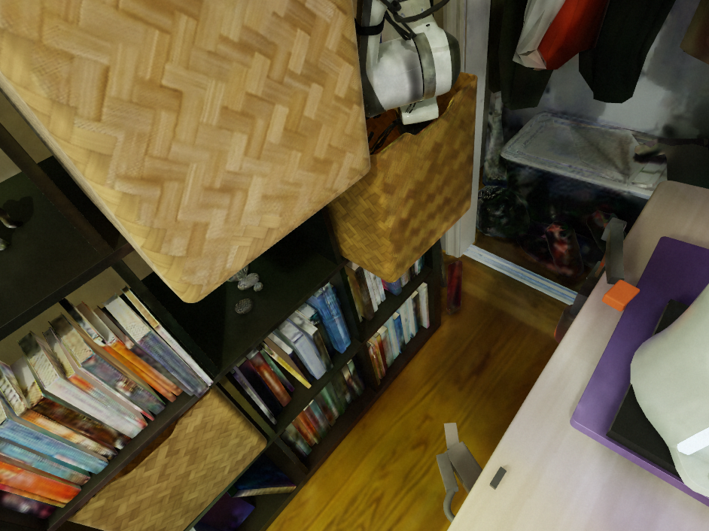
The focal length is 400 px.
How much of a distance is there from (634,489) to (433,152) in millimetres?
576

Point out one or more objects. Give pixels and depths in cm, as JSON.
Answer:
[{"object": "white paperback", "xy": [59, 389], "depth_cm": 59.3}]

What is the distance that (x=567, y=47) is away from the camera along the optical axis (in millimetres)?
1063

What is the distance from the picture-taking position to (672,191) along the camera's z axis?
0.57 m

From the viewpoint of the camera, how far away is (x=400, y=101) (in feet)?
2.02

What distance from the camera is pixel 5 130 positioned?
405 millimetres

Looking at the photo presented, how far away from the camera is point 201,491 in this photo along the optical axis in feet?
3.04

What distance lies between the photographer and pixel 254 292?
92.1cm

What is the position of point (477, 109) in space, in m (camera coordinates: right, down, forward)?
(0.423, -0.538, 1.378)

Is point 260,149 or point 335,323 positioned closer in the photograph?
point 260,149

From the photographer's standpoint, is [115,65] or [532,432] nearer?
[115,65]

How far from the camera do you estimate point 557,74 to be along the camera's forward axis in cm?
173.8

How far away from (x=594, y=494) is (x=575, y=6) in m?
1.12

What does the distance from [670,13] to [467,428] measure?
1.57m

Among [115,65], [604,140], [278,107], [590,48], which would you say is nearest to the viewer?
[115,65]

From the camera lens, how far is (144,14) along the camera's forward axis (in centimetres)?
28.5

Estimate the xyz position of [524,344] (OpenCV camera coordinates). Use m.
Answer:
(0.641, 0.298, 1.520)

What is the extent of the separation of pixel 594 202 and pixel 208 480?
164.8 cm
